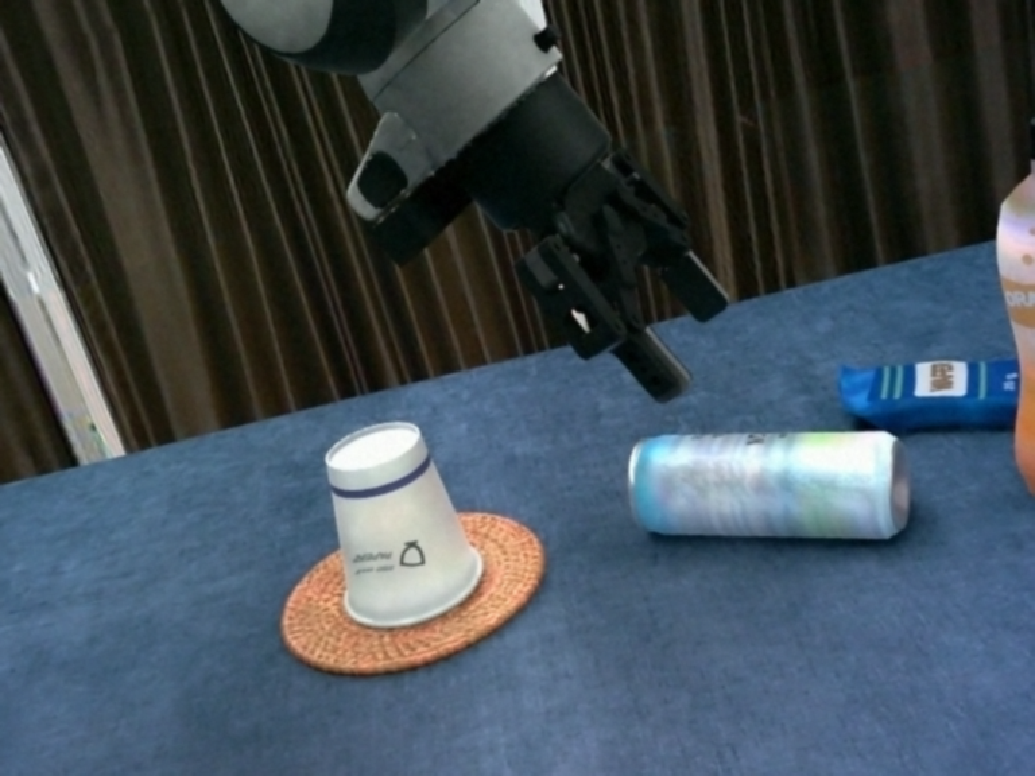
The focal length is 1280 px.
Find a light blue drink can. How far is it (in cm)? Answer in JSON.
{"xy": [692, 482], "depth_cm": 69.9}
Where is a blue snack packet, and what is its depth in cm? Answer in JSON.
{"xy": [985, 404], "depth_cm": 75.1}
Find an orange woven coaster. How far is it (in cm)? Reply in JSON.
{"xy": [351, 652], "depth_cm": 69.7}
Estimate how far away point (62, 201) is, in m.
1.197
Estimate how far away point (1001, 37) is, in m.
1.235
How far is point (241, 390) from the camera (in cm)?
127.8
